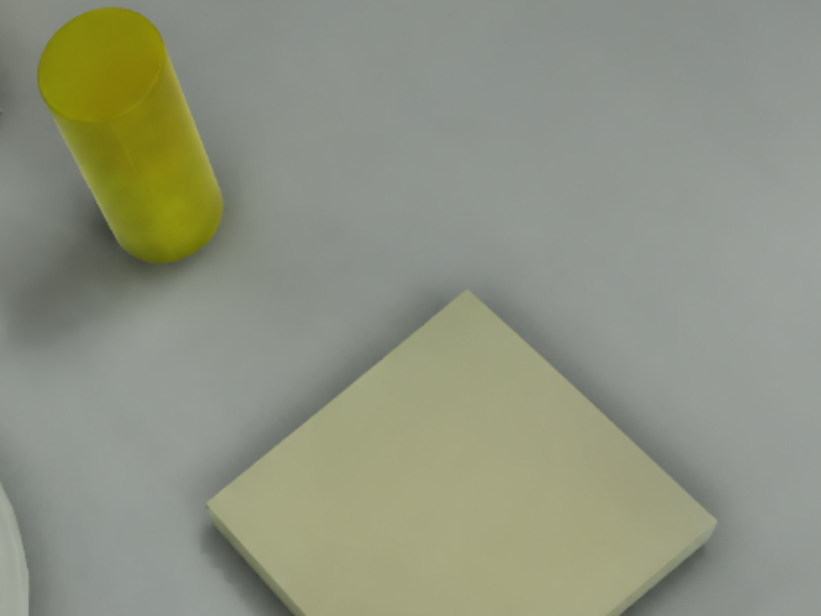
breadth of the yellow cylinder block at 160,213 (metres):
0.028
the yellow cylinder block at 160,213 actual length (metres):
0.064
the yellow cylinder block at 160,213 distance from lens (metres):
0.358
